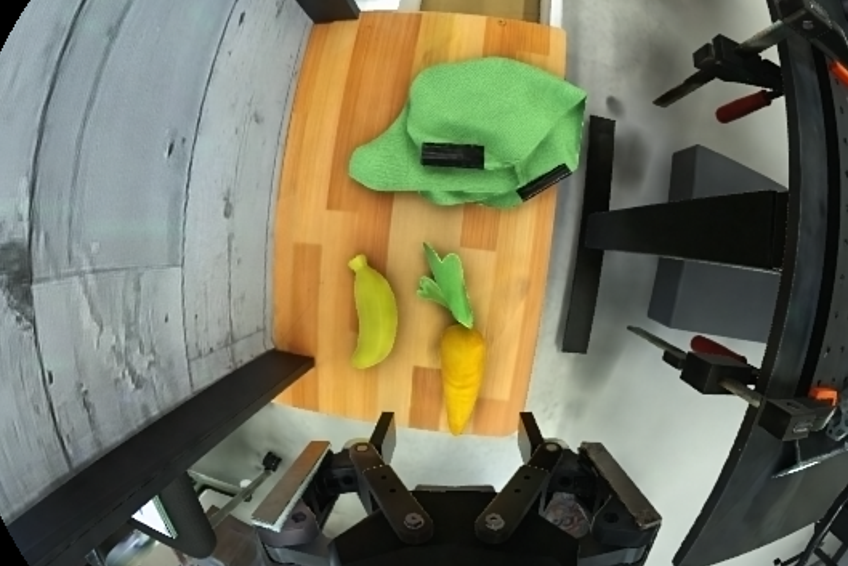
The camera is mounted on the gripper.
How much does the wrist need to advance for the fingertips to be even with the green towel located at x=476, y=143?

94 millimeters

you're the gripper. is the yellow toy food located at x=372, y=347 less than 50 millimeters from your fingertips? Answer yes or no.

no

Going 40 millimeters along the direction the fingers point: short of the carrot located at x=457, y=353 still? Answer yes or no.

yes

What lateral and vertical jog brings the TCP onto the line toward the green towel located at x=476, y=143?

16 millimeters right, 185 millimeters up

Does the surface at x=319, y=273 sit on the left-hand side of the gripper in this picture? Answer yes or no.

yes

Calculate the tool-frame translation, excluding approach, that aligns the gripper with the carrot.

0 millimeters right, 21 millimeters up

Is the surface at x=319, y=273 still farther away than 50 millimeters along the line the tool tip is pointing? Answer yes or no.

yes

